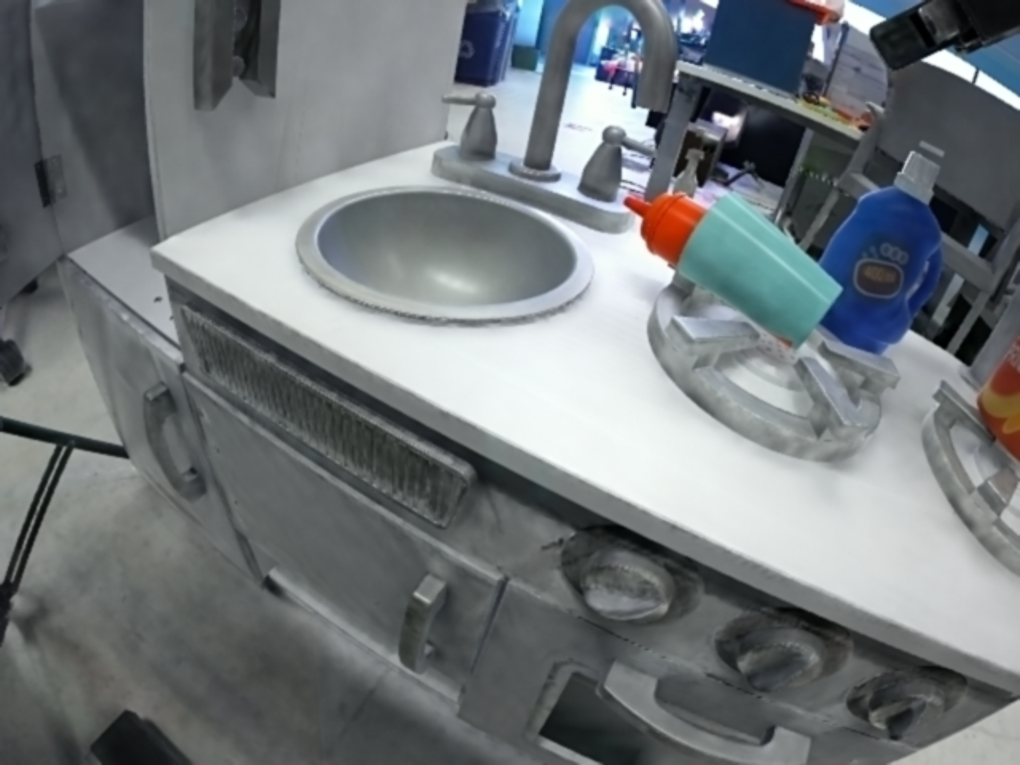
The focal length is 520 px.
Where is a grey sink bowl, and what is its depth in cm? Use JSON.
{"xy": [480, 262], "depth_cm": 34.5}
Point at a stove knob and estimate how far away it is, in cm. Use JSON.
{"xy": [788, 654], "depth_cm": 16.0}
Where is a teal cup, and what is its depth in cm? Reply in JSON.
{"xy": [745, 255], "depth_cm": 20.1}
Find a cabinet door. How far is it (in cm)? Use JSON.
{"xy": [348, 539], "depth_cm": 28.6}
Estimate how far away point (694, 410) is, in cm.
20.3
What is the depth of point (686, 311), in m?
0.264
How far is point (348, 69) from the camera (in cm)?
30.0
